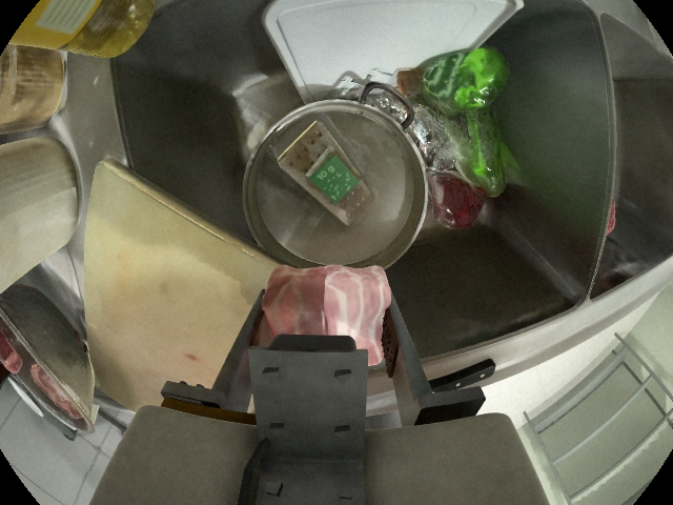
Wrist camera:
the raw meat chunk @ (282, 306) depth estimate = 14.0 cm
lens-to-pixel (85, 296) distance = 19.0 cm
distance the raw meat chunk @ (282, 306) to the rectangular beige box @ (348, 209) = 25.5 cm
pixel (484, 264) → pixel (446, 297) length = 10.9 cm
